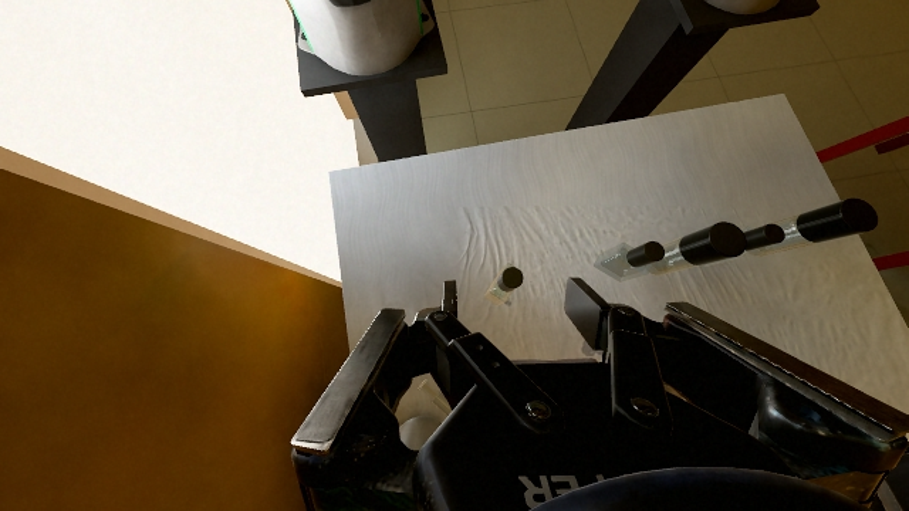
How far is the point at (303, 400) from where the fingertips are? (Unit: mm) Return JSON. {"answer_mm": 305}
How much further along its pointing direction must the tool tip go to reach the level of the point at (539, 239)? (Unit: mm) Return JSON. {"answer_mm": 180}
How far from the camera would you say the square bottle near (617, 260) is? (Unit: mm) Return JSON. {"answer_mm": 296}
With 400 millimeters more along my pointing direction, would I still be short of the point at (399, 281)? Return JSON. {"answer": false}
